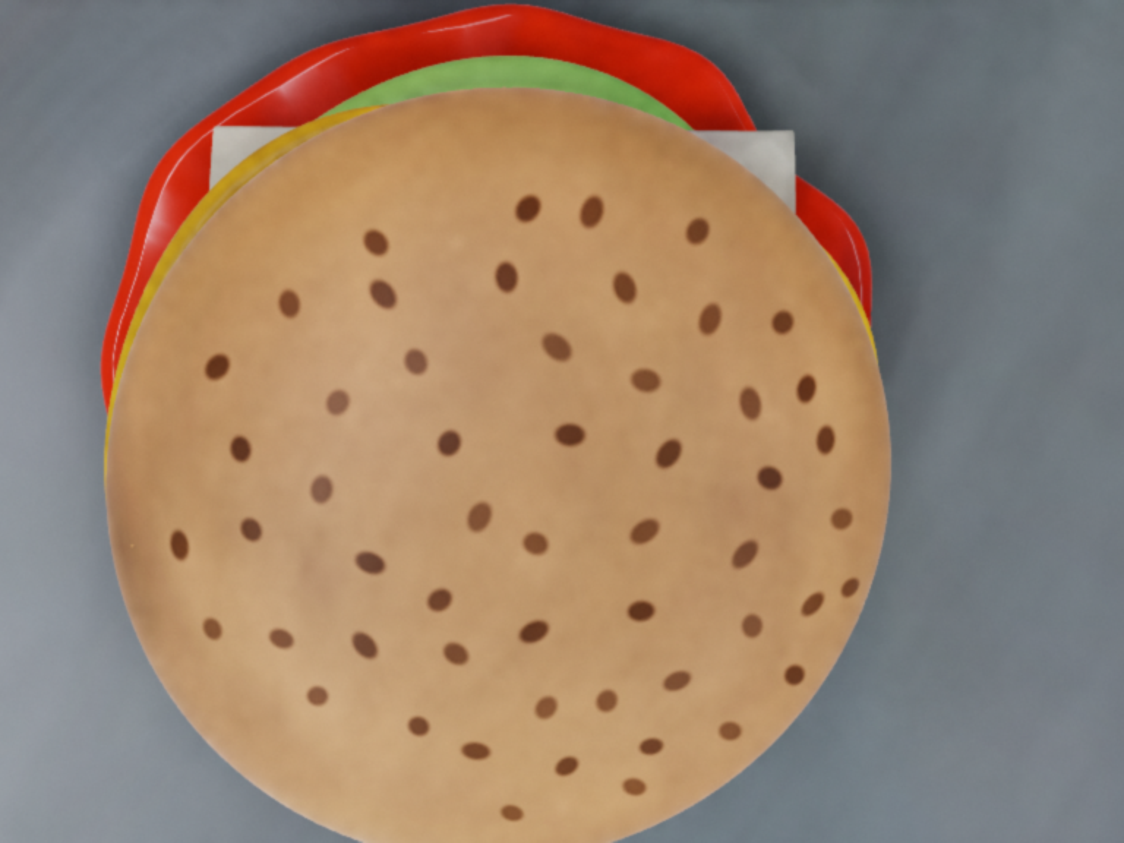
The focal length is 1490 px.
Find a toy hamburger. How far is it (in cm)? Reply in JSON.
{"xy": [593, 520], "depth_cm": 10.8}
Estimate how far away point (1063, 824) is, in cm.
18.6
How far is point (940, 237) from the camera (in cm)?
16.9
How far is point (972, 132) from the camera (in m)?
0.166
